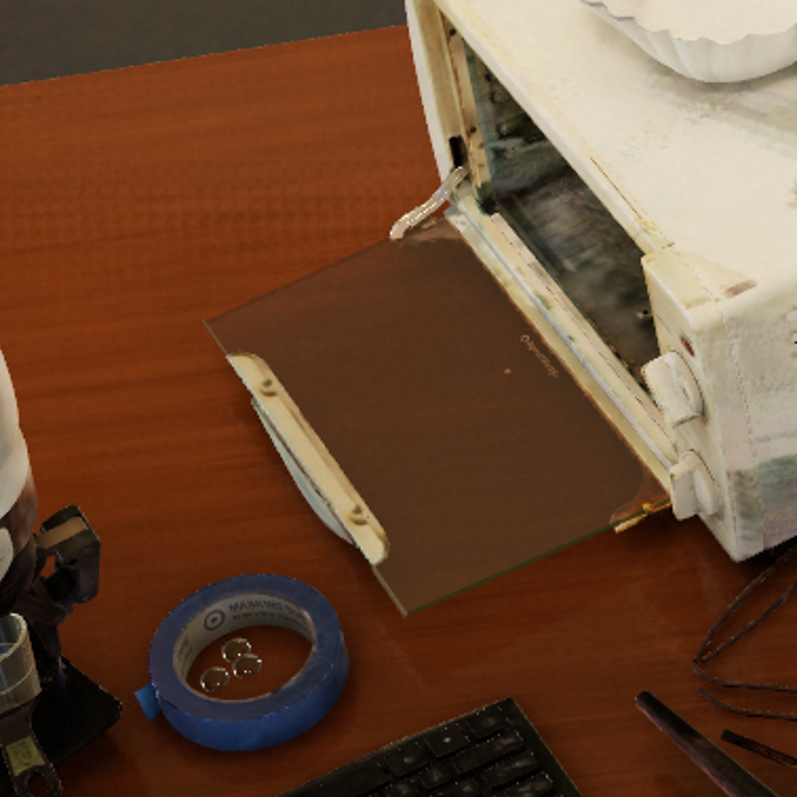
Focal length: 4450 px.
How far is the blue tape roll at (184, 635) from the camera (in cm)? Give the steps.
True size ≈ 11.0 cm
Opposite edges: (156, 632), (341, 691)
Size in pixels = √((341 - 156)² + (691 - 632)²) = 194 px
Depth = focal length × true size / size in pixels = 4450 × 11.0 / 194 = 252.3 cm
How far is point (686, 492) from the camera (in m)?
2.384
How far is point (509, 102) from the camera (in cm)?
258.9
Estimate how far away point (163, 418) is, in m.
2.607
